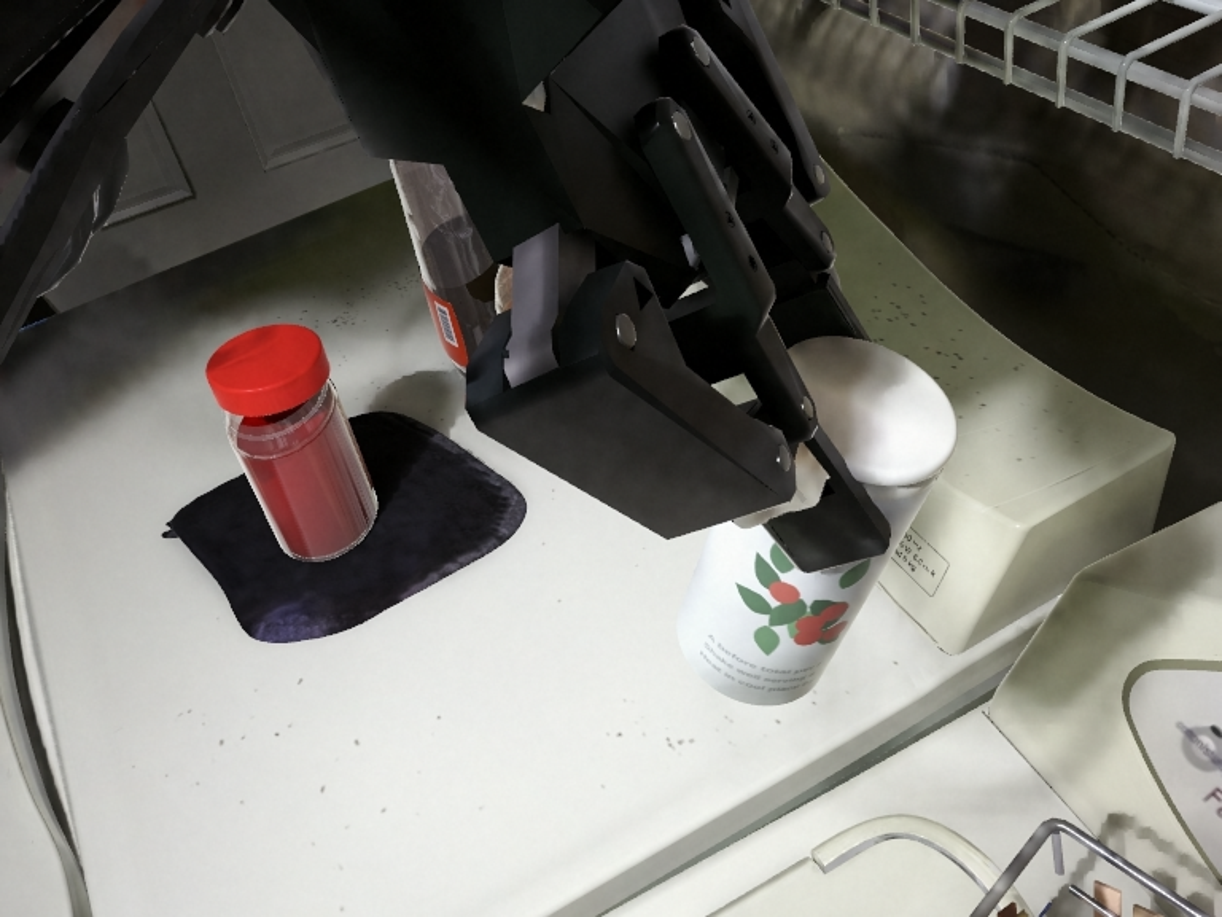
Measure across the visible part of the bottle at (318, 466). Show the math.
Physical size ~ 6.5 cm
Endpoints: (254, 492), (359, 451)
Size in pixels = sqrt((359 - 254)**2 + (492 - 451)**2) = 113 px
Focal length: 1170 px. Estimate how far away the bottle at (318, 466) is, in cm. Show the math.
Distance from the camera = focal length * physical size / size in pixels = 1170 * 6.5 / 113 = 67.3 cm
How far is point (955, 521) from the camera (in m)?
0.582
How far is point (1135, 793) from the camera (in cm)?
49.1
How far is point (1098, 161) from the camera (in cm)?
84.9
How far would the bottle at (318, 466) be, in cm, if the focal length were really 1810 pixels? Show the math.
Distance from the camera = focal length * physical size / size in pixels = 1810 * 6.5 / 113 = 104.1 cm
